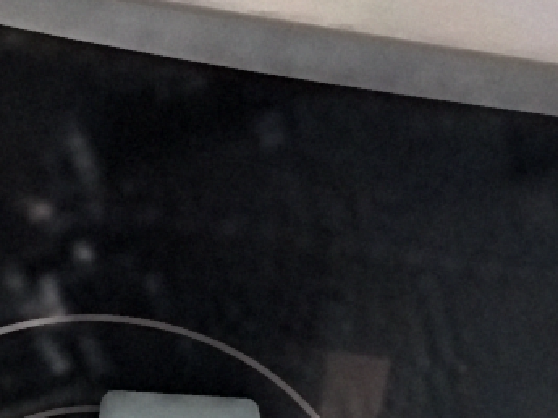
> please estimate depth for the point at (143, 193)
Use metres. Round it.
I'd estimate 0.16 m.
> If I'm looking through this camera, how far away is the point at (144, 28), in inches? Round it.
The camera is 6 in from the point at (144, 28).
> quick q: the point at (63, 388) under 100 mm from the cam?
No.
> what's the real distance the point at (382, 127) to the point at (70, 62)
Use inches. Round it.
About 2 in.
